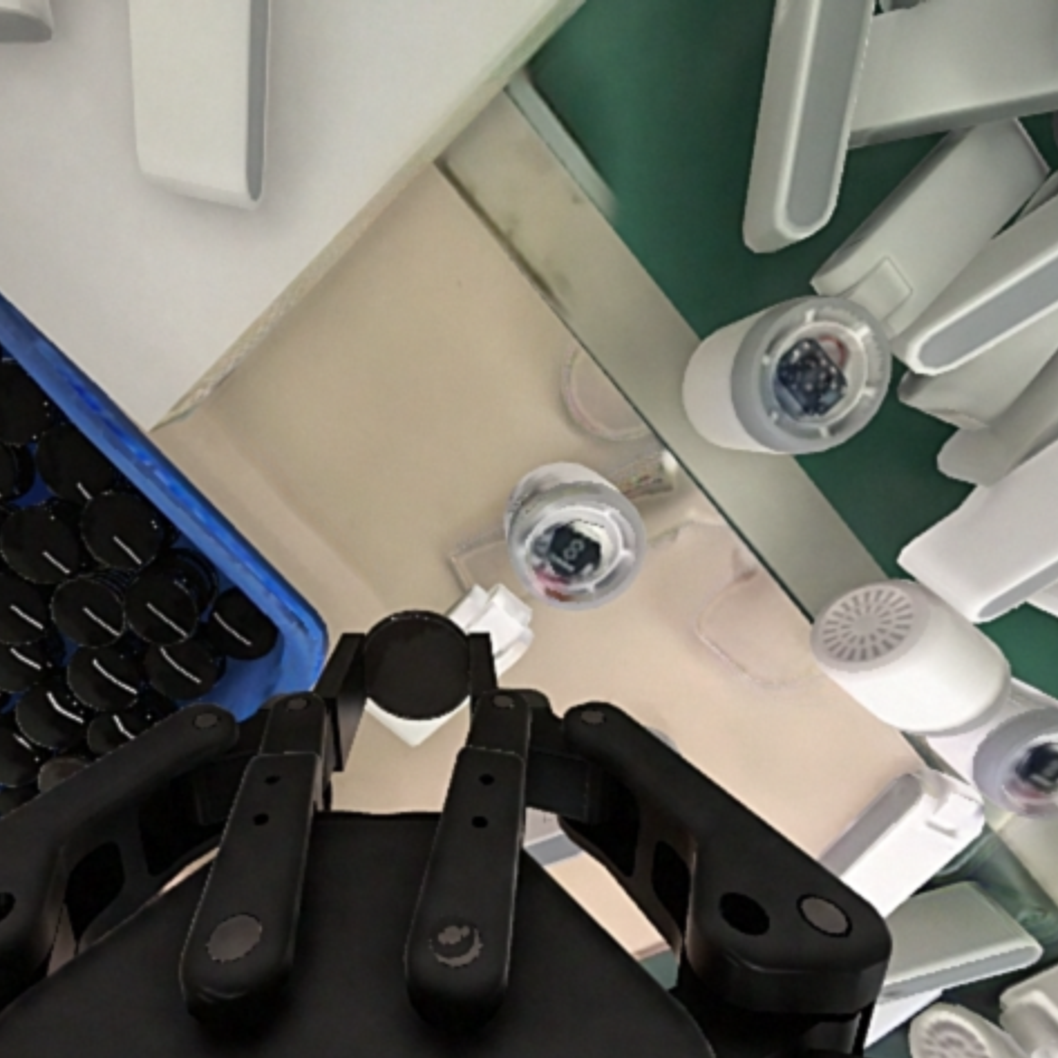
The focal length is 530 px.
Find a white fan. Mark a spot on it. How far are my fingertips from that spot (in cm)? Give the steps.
Where the fingertips would meet: at (417, 661), depth ~ 16.4 cm
White fan: at (200, 77), depth ~ 17.2 cm
Ahead = object depth - fingertip depth = 17.2 - 16.4 = 0.8 cm
Right of the fingertips ~ -7.1 cm
Down from the fingertips ~ -18.7 cm
Total distance = sqrt(ahead**2 + right**2 + down**2) = sqrt(0.8**2 + (-7.1)**2 + (-18.7)**2) = 20.0 cm
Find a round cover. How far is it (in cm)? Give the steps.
Position in the image: (426, 660)
Edges: (365, 668), (467, 661)
Size in the image = sqrt((467 - 365)**2 + (668 - 661)**2) = 102 px
Actual size ~ 3.1 cm
Depth = focal length * actual size / size in the image = 530 * 3.1 / 102 = 16.1 cm
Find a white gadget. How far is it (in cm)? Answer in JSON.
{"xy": [1009, 555], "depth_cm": 21.2}
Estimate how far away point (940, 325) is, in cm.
20.3
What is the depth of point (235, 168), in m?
0.18
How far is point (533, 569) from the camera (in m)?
0.23
